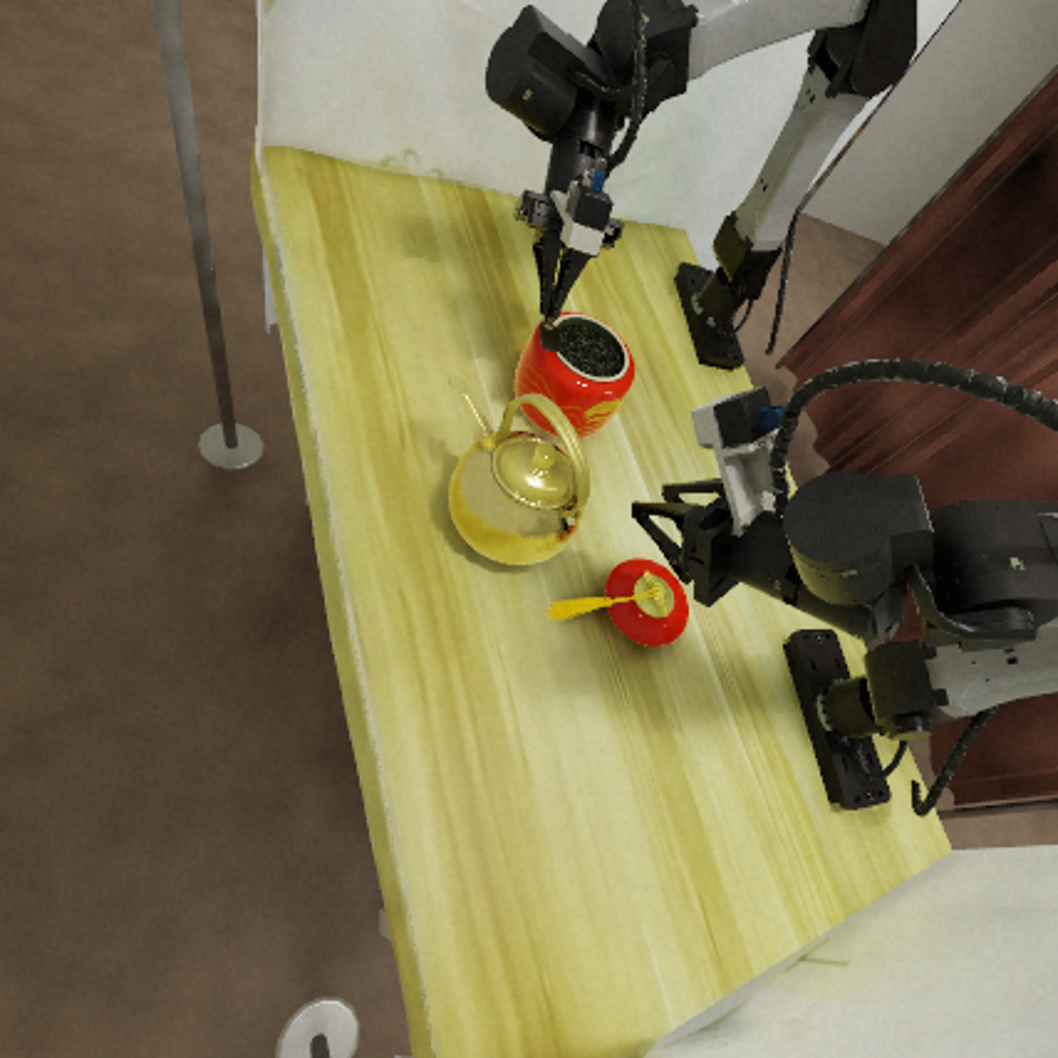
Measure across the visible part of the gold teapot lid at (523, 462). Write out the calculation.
Real size ≈ 8.0 cm
Edges: (502, 441), (564, 502)
Apparent size = √((564 - 502)² + (502 - 441)²) = 87 px
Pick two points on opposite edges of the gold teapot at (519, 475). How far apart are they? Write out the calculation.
Real size ≈ 15.7 cm
Edges: (519, 397), (519, 564)
Apparent size = 564 - 397 = 167 px
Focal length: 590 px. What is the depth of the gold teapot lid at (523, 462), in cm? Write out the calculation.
Distance from the camera = focal length × real size / apparent size = 590 × 8.0 / 87 = 54.3 cm
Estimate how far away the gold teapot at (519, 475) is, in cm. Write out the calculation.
Distance from the camera = focal length × real size / apparent size = 590 × 15.7 / 167 = 55.5 cm
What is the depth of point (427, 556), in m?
0.57
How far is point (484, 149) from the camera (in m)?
0.80
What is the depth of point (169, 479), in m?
1.21
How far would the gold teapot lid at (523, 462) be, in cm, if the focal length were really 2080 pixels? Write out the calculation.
Distance from the camera = focal length × real size / apparent size = 2080 × 8.0 / 87 = 191.3 cm
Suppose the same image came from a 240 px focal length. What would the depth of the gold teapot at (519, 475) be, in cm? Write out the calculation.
Distance from the camera = focal length × real size / apparent size = 240 × 15.7 / 167 = 22.6 cm
